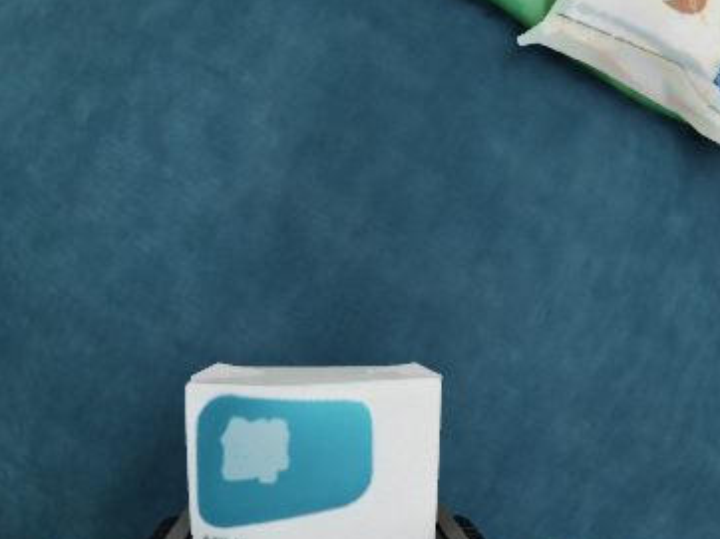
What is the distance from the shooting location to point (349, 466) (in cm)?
12.0

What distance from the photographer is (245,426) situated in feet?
0.390

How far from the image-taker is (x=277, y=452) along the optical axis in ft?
0.390

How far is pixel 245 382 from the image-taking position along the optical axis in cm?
12.3

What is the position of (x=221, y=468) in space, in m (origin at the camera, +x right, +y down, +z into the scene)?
(-0.034, 0.050, 0.118)

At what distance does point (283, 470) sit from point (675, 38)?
26.7 centimetres

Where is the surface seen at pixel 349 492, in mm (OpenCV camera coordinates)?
(-2, 56, 120)

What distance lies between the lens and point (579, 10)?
0.228 m

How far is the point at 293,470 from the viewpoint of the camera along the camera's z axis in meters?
0.119

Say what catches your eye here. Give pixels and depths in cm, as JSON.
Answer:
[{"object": "white snack bag", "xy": [647, 8], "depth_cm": 21.3}]

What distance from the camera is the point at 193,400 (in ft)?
0.389

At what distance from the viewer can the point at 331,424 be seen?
121mm
